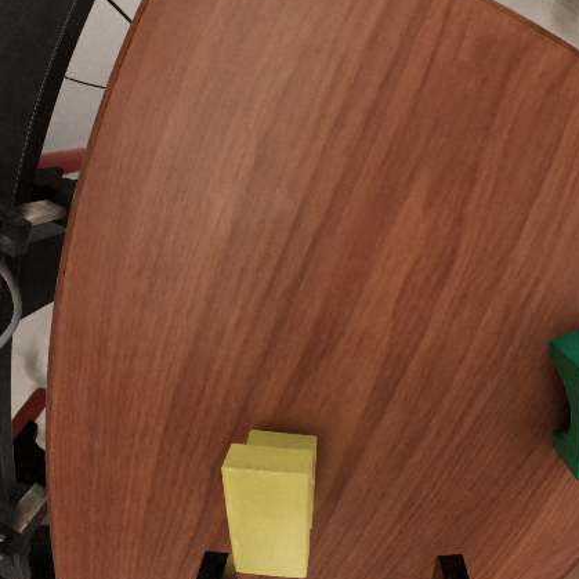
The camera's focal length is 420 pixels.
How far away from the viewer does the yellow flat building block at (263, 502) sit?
~13.2 centimeters
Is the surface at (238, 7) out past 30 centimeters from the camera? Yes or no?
no
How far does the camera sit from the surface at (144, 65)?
~13.8 centimeters
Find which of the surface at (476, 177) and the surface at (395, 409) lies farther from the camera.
the surface at (395, 409)
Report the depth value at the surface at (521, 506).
~18.0 centimeters
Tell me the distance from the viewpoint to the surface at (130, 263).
~16.1 centimeters
